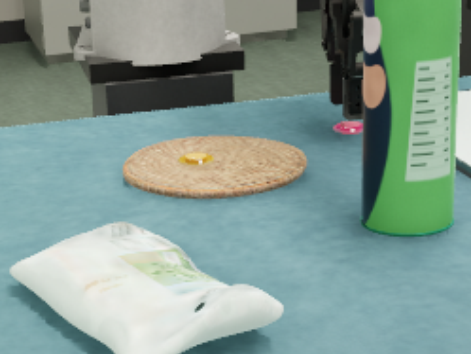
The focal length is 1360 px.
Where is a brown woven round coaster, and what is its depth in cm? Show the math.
Location: (248, 156)
Endpoints: (122, 167), (306, 167)
Size in pixels = 306 - 122 = 184 px
True size ≈ 15.6 cm
Distance = focal length * true size / size in pixels = 1360 * 15.6 / 184 = 115.3 cm
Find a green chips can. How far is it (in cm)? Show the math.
Location: (398, 118)
Endpoints: (363, 106), (457, 107)
Size in pixels = sqrt((457 - 363)^2 + (107 - 106)^2) = 94 px
True size ≈ 6.6 cm
Distance = focal length * true size / size in pixels = 1360 * 6.6 / 94 = 95.5 cm
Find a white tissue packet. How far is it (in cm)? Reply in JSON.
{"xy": [101, 294], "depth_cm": 86.1}
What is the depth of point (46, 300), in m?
0.904
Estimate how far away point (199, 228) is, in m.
1.043
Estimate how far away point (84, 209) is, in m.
1.099
